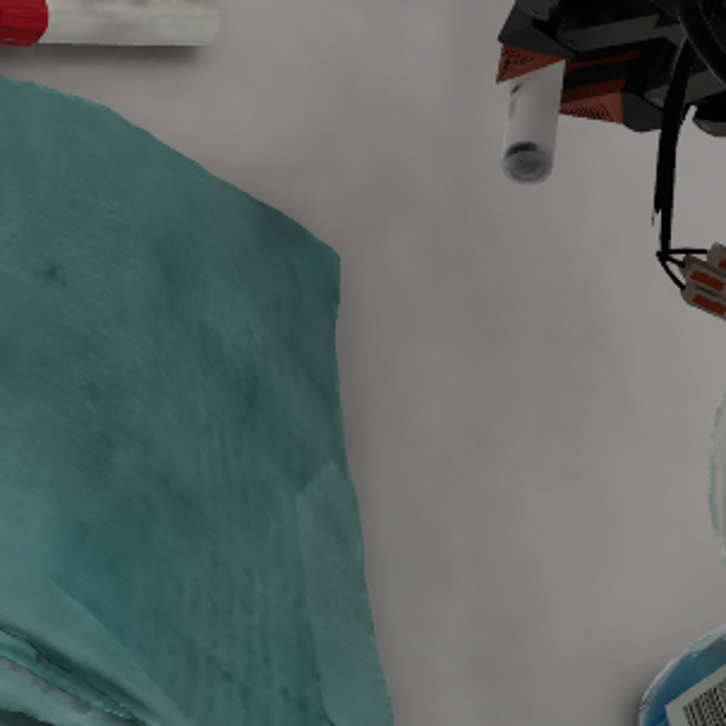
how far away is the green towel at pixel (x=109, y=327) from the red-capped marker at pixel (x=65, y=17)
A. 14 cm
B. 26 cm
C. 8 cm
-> A
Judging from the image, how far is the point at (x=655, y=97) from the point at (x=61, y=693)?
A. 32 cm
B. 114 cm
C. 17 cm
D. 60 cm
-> A
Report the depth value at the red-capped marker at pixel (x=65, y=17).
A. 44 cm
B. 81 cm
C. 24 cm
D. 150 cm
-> D
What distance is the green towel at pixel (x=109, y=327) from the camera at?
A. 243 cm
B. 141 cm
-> B
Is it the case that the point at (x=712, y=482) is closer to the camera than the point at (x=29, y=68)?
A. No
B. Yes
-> B
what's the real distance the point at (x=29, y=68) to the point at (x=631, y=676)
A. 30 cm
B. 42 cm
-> A
